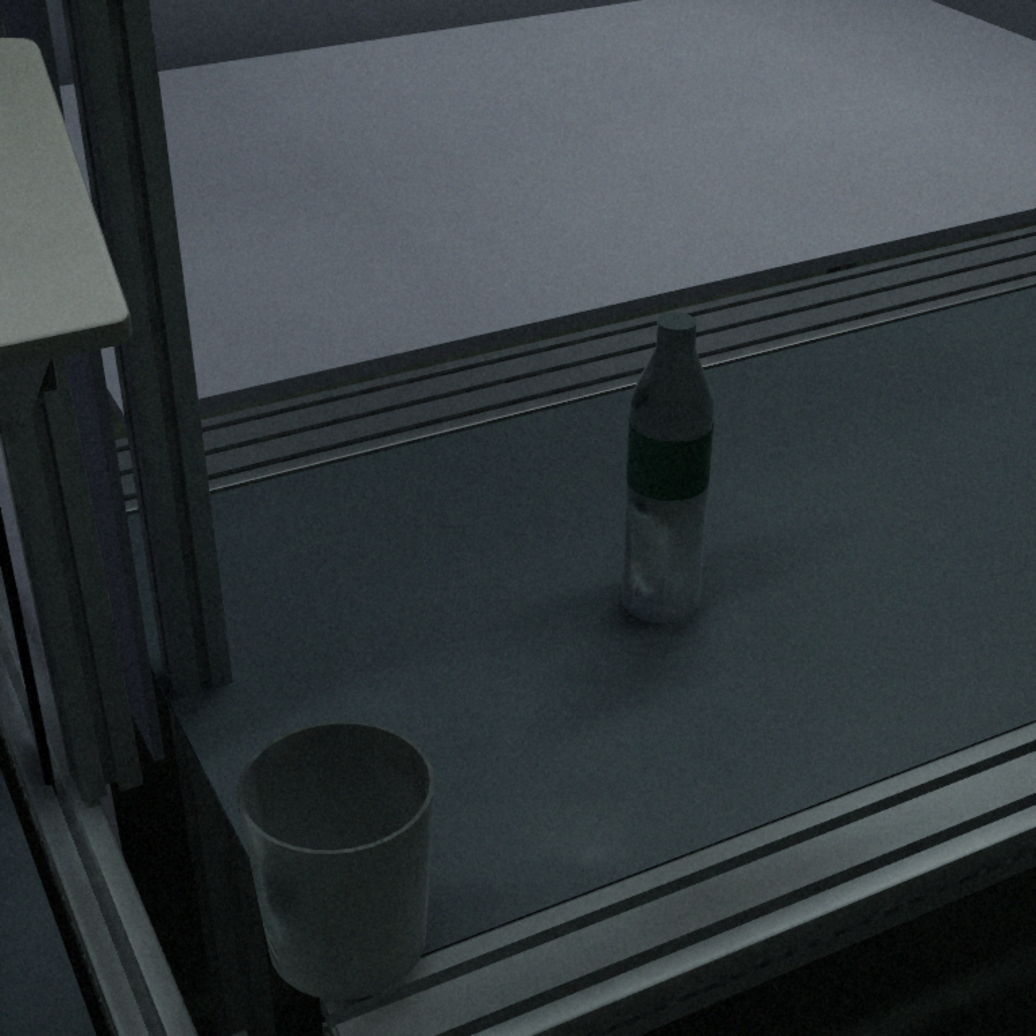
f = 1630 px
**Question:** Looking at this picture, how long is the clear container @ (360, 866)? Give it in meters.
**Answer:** 0.115

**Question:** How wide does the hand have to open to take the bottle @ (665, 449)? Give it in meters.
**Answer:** 0.044

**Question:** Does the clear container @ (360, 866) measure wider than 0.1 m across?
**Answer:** No

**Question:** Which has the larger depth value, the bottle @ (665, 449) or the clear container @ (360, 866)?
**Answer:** bottle

